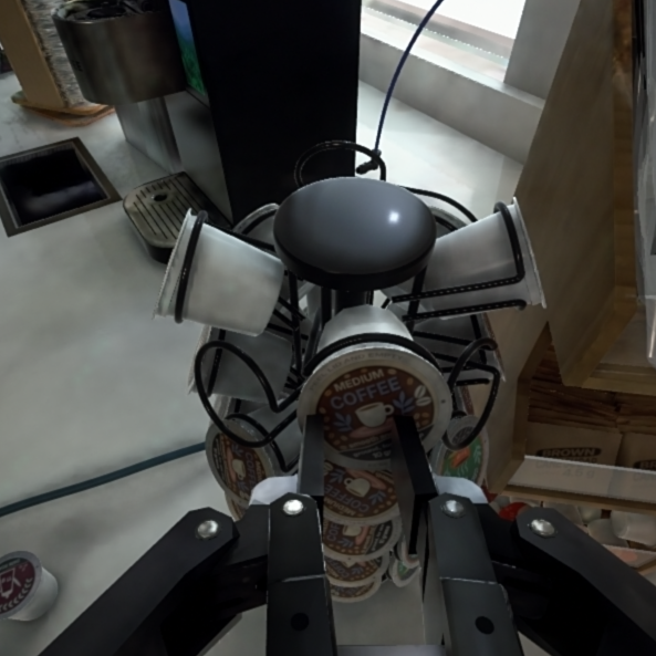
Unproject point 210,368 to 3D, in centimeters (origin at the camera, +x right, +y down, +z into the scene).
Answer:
(-5.7, 2.0, 21.9)

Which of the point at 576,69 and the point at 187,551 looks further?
the point at 576,69

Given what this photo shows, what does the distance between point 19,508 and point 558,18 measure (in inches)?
39.53

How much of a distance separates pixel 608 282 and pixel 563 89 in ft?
0.46

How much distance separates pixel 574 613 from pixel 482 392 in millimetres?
270

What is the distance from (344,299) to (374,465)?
8.0 centimetres

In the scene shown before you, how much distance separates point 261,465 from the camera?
21.5 cm

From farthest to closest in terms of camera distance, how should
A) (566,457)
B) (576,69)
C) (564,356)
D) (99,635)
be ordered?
1. (566,457)
2. (576,69)
3. (564,356)
4. (99,635)

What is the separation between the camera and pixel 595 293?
19.2cm

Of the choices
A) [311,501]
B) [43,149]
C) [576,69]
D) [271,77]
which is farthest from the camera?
[43,149]

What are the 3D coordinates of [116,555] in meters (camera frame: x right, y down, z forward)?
(-0.195, 0.211, 0.410)

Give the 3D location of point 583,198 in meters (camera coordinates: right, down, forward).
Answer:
(0.120, -0.061, 0.214)

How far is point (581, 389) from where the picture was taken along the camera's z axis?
0.31 metres

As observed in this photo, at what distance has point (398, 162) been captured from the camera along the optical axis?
0.89 meters

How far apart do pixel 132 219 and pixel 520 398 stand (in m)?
0.63

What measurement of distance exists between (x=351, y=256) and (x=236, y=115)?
496 mm

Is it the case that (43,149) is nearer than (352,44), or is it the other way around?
(352,44)

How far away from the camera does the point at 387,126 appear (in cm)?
98.9

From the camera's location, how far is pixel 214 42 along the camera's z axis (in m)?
0.51

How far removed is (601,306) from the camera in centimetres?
18.6

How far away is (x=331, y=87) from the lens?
0.63 metres

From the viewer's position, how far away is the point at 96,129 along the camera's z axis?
3.228 feet

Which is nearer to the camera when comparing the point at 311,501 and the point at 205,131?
the point at 311,501
